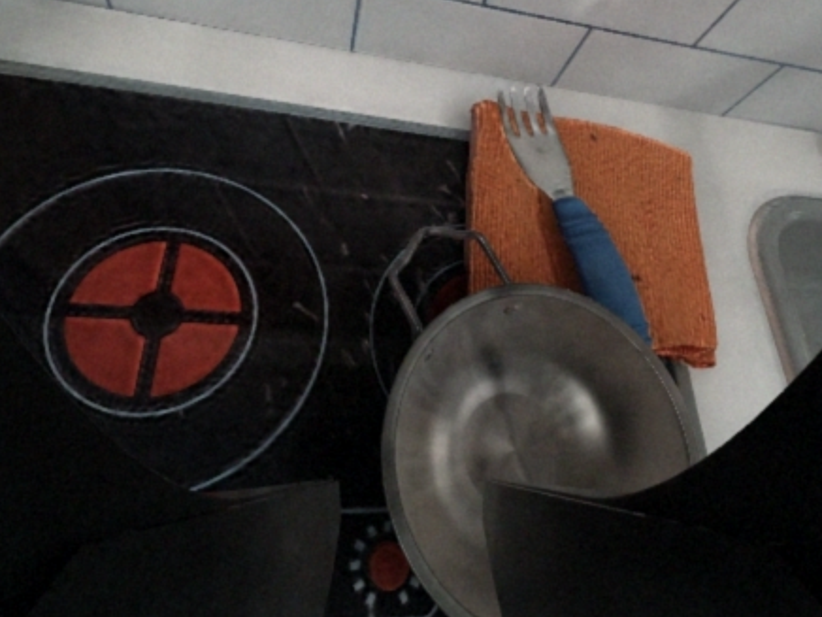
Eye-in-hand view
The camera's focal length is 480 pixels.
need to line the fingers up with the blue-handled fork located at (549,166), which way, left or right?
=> Right
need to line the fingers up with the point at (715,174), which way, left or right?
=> Right
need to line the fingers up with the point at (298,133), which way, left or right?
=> Left
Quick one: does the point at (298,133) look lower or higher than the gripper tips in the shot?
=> Higher
